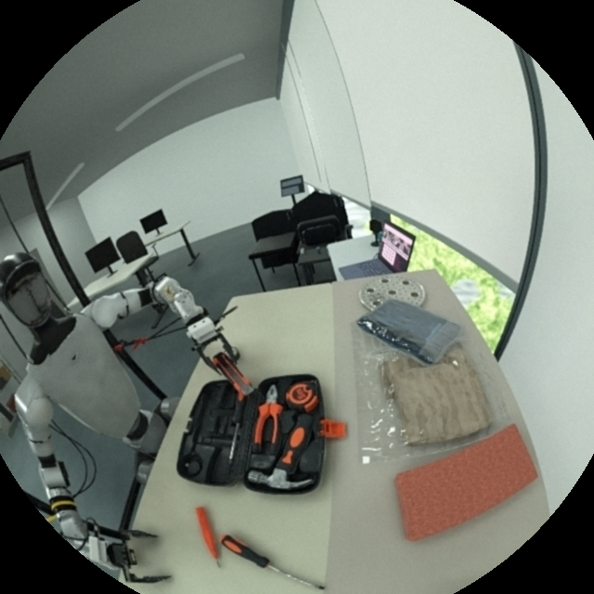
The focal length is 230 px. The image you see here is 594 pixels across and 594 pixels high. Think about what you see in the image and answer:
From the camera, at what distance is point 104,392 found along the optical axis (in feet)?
1.139

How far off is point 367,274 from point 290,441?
841 millimetres

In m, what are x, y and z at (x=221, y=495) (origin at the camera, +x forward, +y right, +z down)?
(0.294, -0.137, 0.358)

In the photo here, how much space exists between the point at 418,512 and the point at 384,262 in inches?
40.28

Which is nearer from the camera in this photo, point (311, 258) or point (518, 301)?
point (518, 301)

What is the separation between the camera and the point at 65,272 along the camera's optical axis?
667 millimetres

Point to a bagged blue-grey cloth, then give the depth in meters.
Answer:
(398, 330), 0.476 meters

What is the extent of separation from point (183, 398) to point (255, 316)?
1.134ft

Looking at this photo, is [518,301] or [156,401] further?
[156,401]

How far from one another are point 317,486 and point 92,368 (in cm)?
47.6

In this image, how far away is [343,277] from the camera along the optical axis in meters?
1.065

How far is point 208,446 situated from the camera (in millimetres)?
363

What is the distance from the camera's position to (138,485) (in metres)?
0.789

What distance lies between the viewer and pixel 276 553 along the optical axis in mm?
194

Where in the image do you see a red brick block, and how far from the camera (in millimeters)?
[437,501], 183 millimeters

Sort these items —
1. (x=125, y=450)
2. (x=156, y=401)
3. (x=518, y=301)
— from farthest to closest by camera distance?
(x=156, y=401)
(x=125, y=450)
(x=518, y=301)

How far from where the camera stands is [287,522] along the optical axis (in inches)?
9.55

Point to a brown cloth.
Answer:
(421, 409)

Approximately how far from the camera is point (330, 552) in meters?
0.186

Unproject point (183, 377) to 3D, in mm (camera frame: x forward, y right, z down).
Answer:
(1647, -924, 652)
